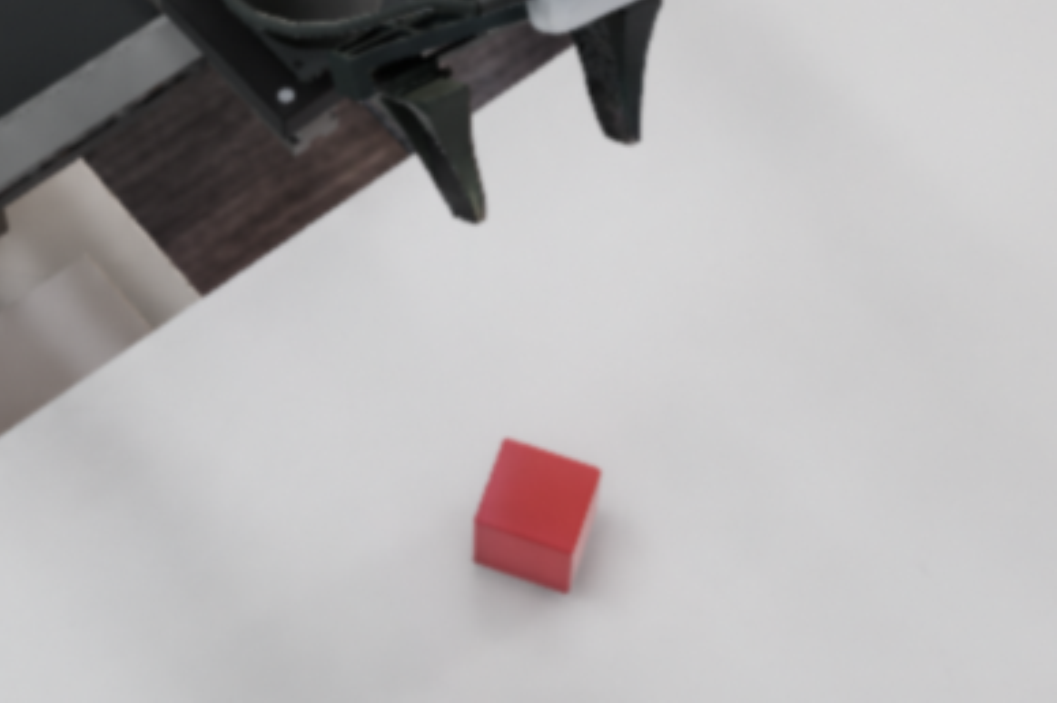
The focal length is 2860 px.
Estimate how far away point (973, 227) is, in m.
1.503
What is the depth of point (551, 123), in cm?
154.9
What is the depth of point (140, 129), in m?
2.452
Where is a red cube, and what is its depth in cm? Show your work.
Pixel: (538, 549)
Opposite edges: (514, 577), (555, 453)
Size in the image = sqrt((555 - 514)**2 + (577 - 453)**2) = 131 px
Actual size ~ 6.5 cm
Depth = focal length * actual size / size in the image = 2860 * 6.5 / 131 = 141.9 cm
